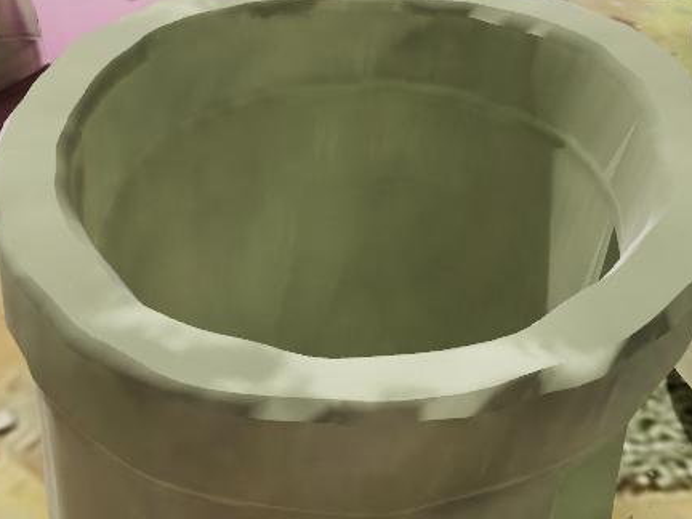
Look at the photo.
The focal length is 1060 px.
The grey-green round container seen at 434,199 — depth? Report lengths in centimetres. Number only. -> 13.7
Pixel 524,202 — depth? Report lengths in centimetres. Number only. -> 12.7
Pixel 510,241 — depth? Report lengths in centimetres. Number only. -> 13.2
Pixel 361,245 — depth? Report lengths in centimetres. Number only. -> 14.5
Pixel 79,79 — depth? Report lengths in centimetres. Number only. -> 10.3
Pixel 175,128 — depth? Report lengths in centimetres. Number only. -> 11.7
